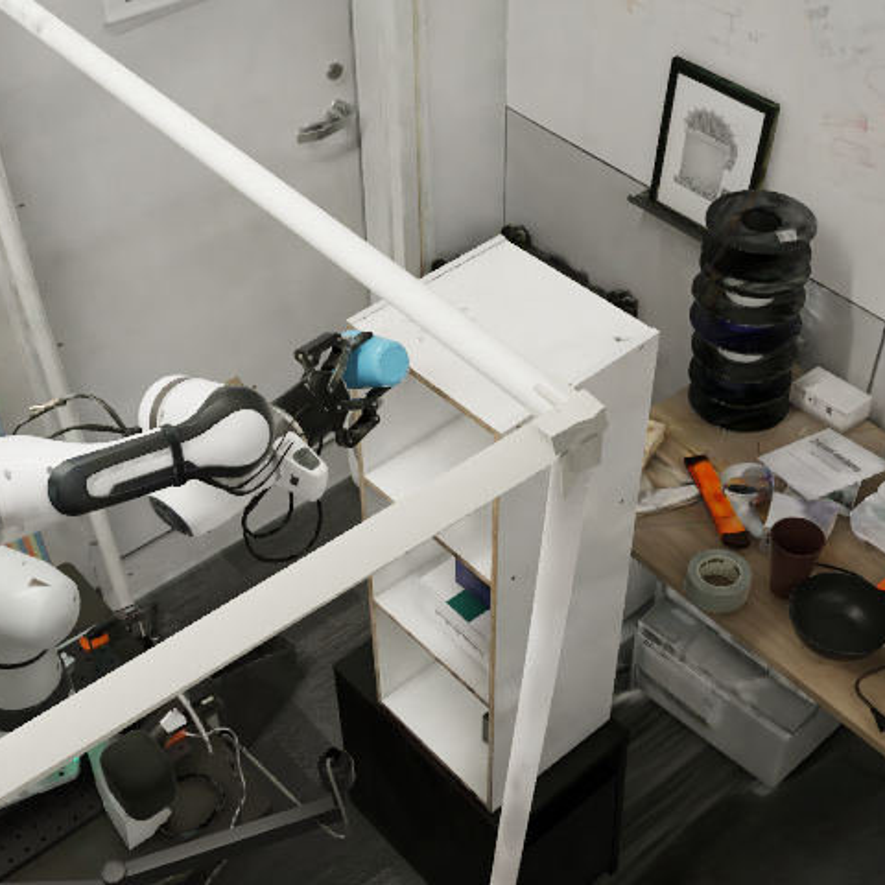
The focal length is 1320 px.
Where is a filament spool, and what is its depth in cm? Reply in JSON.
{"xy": [725, 367], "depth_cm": 253.4}
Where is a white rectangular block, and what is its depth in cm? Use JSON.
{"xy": [817, 391], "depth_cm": 259.6}
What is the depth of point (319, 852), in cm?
279.0
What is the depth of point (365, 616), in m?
3.236
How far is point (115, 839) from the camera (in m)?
1.850
